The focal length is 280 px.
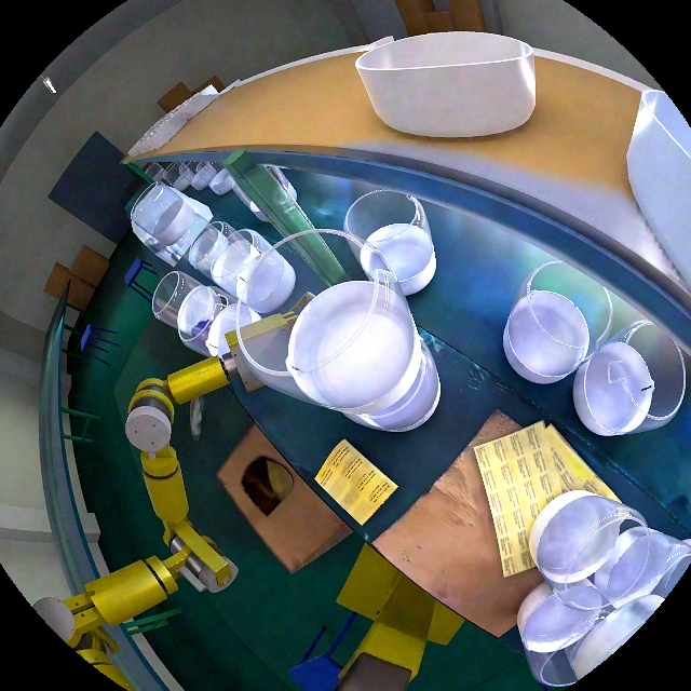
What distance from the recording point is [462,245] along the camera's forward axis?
25.00 inches

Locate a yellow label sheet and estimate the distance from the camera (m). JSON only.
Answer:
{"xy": [513, 463], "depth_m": 0.435}

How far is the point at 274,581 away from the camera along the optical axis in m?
1.19

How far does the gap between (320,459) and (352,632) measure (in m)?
1.32

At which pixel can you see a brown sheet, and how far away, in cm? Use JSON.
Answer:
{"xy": [459, 568], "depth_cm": 40.4}

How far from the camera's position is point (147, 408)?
0.28m

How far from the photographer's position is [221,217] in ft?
3.74

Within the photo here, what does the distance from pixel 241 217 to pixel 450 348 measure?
1.00m

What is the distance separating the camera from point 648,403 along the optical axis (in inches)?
11.87

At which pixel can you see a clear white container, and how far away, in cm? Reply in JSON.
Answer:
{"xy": [343, 358], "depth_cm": 21.1}

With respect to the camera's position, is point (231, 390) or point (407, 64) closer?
point (407, 64)

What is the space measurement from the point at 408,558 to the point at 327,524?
24.1 cm

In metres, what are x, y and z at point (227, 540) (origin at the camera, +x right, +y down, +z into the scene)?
(-0.753, 1.241, 1.382)

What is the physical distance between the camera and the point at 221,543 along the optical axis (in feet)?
4.55

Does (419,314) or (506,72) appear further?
(419,314)

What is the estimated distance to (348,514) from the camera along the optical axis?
53.2cm

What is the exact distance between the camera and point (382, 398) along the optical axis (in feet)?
1.04

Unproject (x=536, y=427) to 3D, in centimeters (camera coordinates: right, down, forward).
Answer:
(36.1, 15.4, 43.3)

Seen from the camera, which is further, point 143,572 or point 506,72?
point 143,572

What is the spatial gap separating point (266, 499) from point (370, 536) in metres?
0.52
